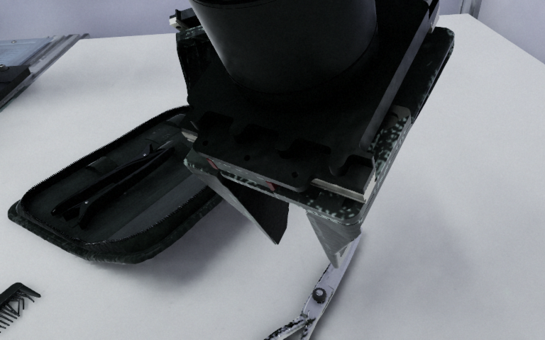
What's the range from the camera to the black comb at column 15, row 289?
About 28.0 cm

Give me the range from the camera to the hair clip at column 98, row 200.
About 33.8 cm

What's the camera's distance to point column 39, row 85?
About 58.3 cm

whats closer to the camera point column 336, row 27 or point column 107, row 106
Point column 336, row 27

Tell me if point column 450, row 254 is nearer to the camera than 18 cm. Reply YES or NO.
NO

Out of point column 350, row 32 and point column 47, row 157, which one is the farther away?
Point column 47, row 157

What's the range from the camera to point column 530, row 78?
About 51.4 cm

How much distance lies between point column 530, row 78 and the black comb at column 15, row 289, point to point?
About 58.9 cm

